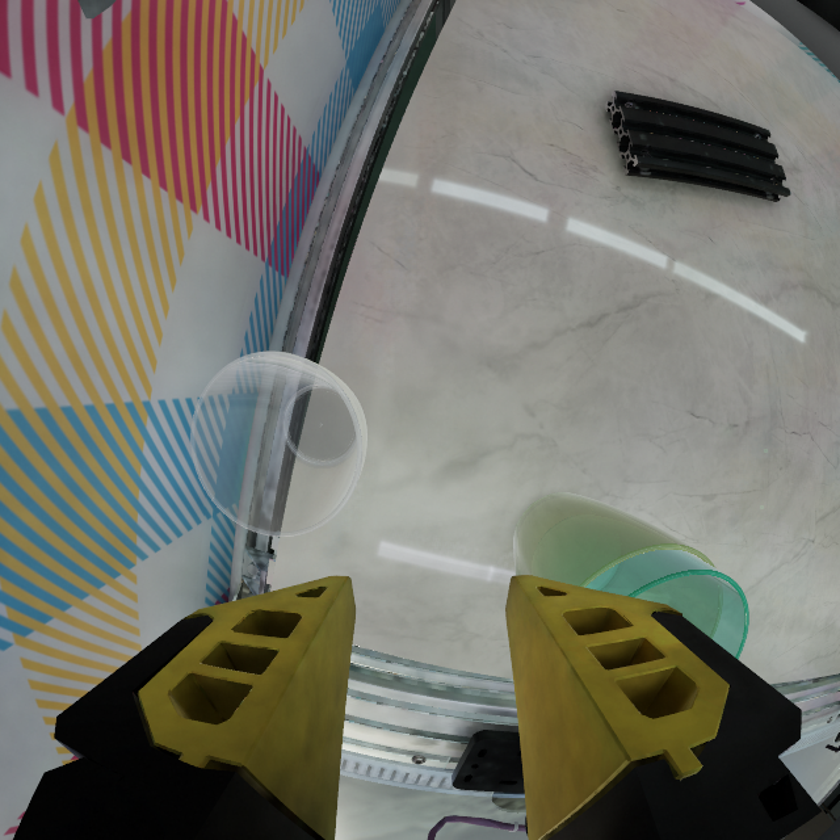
the pale green cup near (596, 541) lateral side vs the fingertips: Right
lateral correction for the black slotted bar: Right
sideways alignment to the clear cup near (309, 463): 6.8 centimeters left
end effector to the clear cup near (309, 463) axial: 13.4 centimeters
the spot at pixel (391, 676) side-to-side offset relative to the gripper: 2.5 centimeters left
claw alignment to the spot at pixel (469, 709): 3.4 centimeters right, 22.3 centimeters down
the pale green cup near (596, 541) range from camera: 13.8 centimeters
